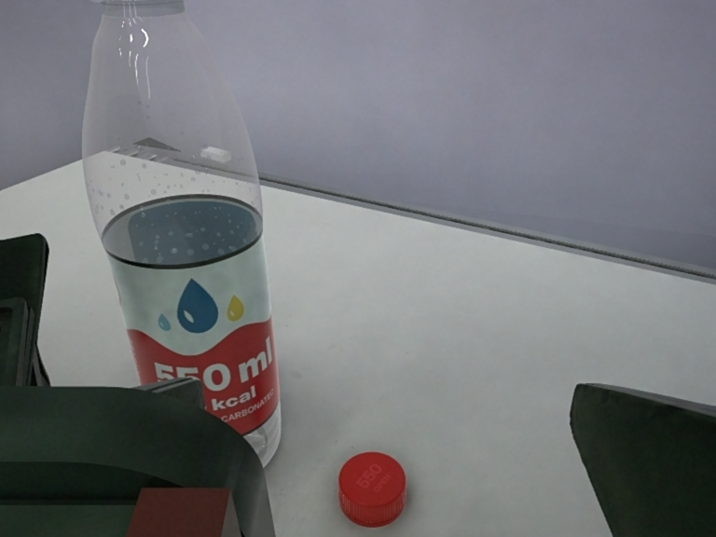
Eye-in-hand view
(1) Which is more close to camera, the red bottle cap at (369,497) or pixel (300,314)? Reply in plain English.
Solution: That's the red bottle cap at (369,497).
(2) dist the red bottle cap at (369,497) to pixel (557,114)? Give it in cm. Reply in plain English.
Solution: The distance is about 38.5 centimeters.
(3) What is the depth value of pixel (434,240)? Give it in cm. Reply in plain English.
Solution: Approximately 48.9 centimeters.
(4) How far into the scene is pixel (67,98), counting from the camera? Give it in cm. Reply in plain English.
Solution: Close to 66.4 centimeters.
